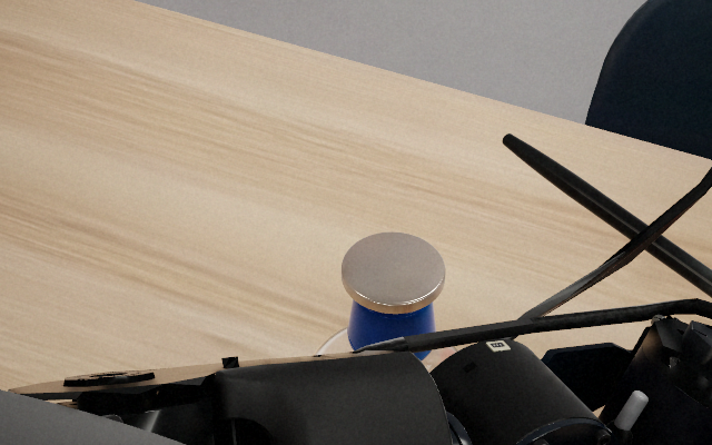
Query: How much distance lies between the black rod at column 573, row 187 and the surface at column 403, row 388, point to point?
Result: 36.1 cm.
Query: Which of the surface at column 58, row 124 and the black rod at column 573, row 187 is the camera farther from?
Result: The surface at column 58, row 124.
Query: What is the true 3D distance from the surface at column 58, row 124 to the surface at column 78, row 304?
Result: 15.8 cm.
